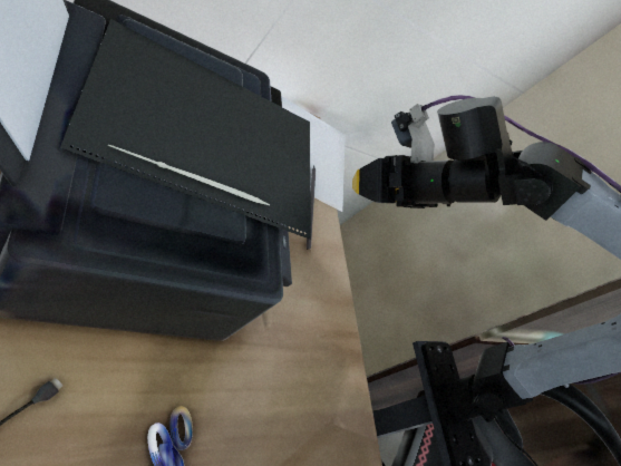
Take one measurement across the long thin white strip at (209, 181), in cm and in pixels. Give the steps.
Physical size ≈ 19.1 cm
Endpoints: (108, 144), (269, 204)
Apparent size = √((269 − 108)² + (204 − 144)²) = 172 px
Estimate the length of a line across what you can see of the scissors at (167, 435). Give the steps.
Physical size ≈ 4.8 cm
Endpoints: (148, 435), (192, 435)
Apparent size = 192 − 148 = 44 px
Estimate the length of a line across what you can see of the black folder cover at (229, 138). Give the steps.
Physical size ≈ 29.3 cm
Endpoints: (86, 83), (309, 169)
Apparent size = √((309 − 86)² + (169 − 83)²) = 239 px
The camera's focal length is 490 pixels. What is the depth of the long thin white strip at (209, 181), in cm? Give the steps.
Distance from the camera = focal length × physical size / apparent size = 490 × 19.1 / 172 = 54.4 cm
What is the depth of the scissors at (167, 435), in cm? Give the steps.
Distance from the camera = focal length × physical size / apparent size = 490 × 4.8 / 44 = 53.5 cm
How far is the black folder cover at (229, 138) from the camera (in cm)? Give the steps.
Distance from the camera = focal length × physical size / apparent size = 490 × 29.3 / 239 = 60.1 cm
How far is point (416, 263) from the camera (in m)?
1.201
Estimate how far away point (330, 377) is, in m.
0.717
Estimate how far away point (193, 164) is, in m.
0.565
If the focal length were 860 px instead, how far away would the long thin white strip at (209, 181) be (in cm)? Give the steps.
Distance from the camera = focal length × physical size / apparent size = 860 × 19.1 / 172 = 95.5 cm
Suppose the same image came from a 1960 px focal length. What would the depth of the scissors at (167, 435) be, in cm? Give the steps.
Distance from the camera = focal length × physical size / apparent size = 1960 × 4.8 / 44 = 213.8 cm
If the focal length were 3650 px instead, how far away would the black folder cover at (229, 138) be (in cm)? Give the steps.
Distance from the camera = focal length × physical size / apparent size = 3650 × 29.3 / 239 = 447.5 cm
